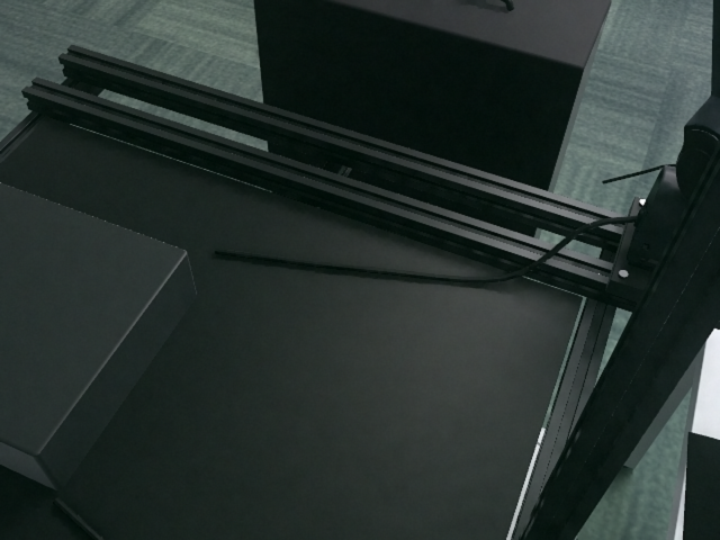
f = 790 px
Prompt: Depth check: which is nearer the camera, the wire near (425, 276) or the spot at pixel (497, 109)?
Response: the wire near (425, 276)

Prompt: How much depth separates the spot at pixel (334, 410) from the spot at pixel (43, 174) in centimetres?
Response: It's 17.8 cm farther away.

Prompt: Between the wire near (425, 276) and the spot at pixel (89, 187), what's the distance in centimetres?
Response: I'd say 39.4 cm.

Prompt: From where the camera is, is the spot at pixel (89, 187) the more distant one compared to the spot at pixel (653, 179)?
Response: No.

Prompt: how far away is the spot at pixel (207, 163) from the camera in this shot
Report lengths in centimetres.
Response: Its depth is about 91.6 cm.

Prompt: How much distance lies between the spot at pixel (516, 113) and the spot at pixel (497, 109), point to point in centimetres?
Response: My estimate is 3.1 cm.

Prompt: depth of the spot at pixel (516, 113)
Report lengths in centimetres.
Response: Its depth is about 126.3 cm.

